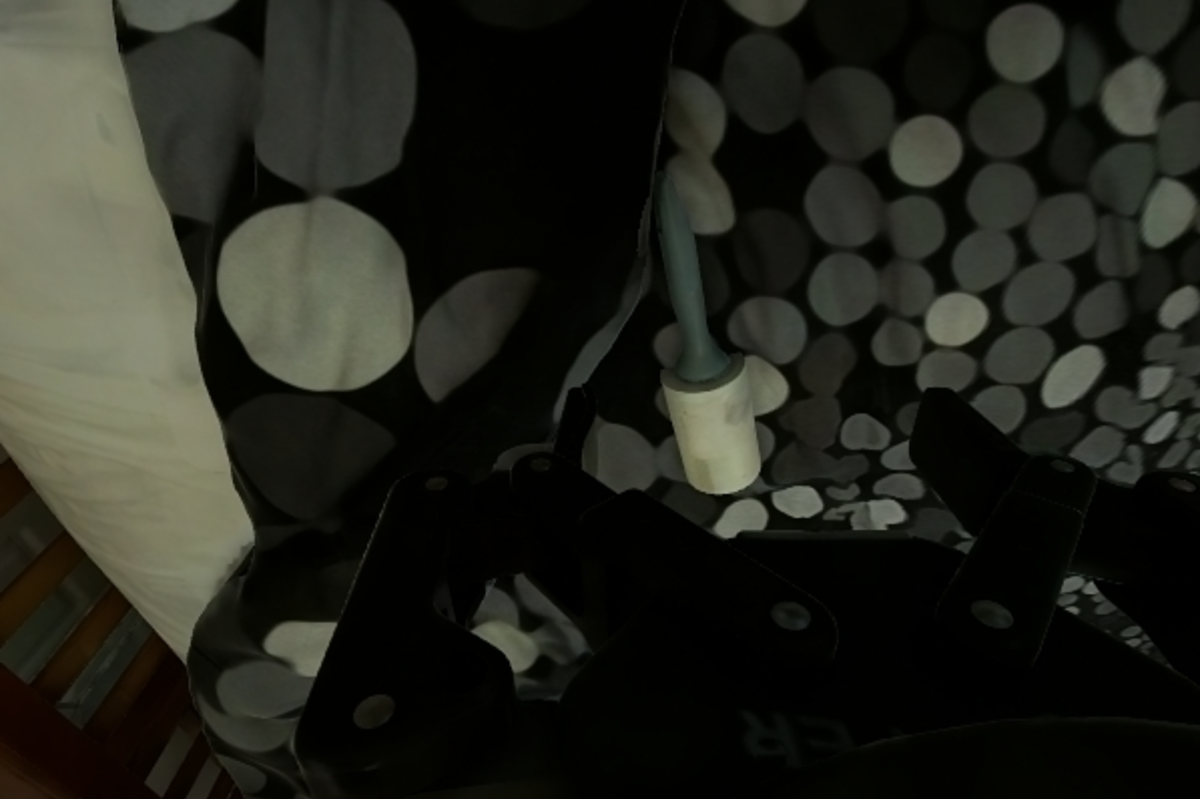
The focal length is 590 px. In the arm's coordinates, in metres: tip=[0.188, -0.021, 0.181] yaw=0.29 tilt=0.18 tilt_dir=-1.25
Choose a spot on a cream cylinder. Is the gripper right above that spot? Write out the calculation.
Cream cylinder: pixel (707, 438)
Where the gripper would land: (686, 168)
Gap right in the picture ≈ 0.022 m
Gap up in the picture ≈ -0.169 m
Picture right, in the arm's axes = (cos(yaw), sin(yaw)) = (cos(0.29), sin(0.29)) = (0.958, 0.286)
Picture up, in the arm's axes = (-sin(yaw), cos(yaw)) = (-0.286, 0.958)
Move = gap right * picture right + gap up * picture up = 0.022 * (0.958, 0.286) + (-0.169) * (-0.286, 0.958) = (0.069, -0.156) m
Goal = tip + move = (0.188, -0.021) + (0.069, -0.156) = (0.257, -0.177) m
Length of the move = sqrt(0.069^2 + (-0.156)^2) = 0.171 m
Lined up (within 0.02 m)? 0.171 >= 0.02, so no
